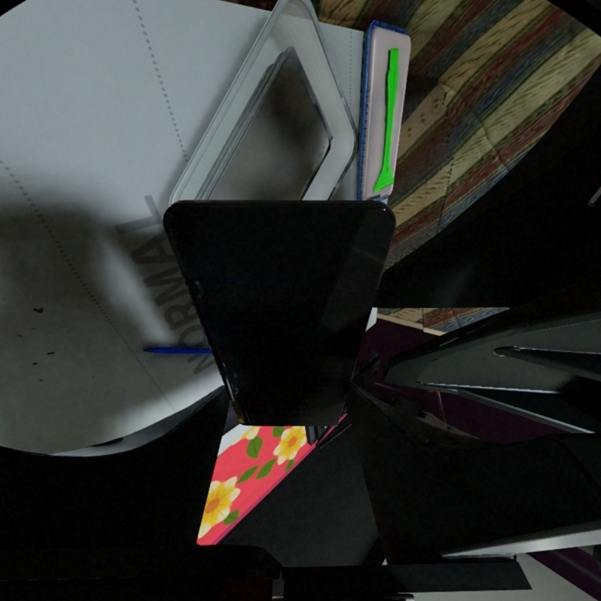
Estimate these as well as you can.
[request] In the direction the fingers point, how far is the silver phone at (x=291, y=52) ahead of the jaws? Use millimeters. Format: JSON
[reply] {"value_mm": 185}
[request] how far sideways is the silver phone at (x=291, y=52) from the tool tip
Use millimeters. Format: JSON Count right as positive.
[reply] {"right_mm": 5}
